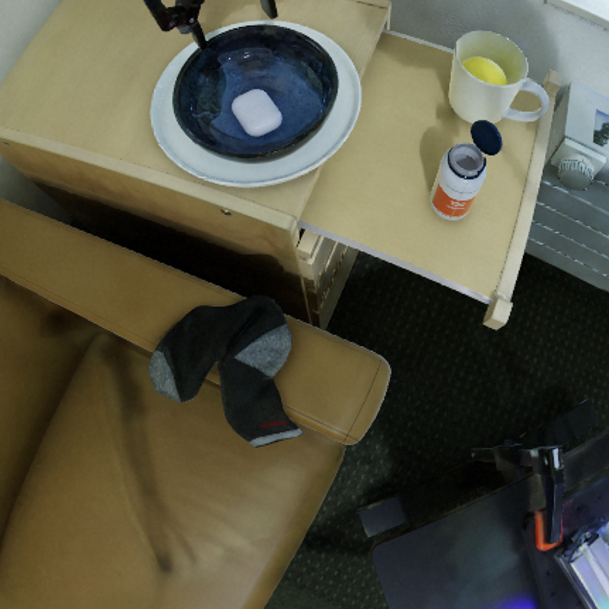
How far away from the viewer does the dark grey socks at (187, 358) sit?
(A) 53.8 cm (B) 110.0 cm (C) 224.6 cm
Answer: A
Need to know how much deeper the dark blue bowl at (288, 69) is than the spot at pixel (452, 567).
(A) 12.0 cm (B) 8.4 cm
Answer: A
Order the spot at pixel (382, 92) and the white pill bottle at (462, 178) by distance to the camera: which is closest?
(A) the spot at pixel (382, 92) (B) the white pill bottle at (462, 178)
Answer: B
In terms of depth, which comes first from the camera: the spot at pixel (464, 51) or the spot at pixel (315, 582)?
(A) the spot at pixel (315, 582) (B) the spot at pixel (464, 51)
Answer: B
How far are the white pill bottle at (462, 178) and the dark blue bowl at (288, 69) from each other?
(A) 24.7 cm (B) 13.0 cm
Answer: A
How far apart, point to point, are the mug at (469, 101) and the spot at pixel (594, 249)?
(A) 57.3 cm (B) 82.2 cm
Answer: A
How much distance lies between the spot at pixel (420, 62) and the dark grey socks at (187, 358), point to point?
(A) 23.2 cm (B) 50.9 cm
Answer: B
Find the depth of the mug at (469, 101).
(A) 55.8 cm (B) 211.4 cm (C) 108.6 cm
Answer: A
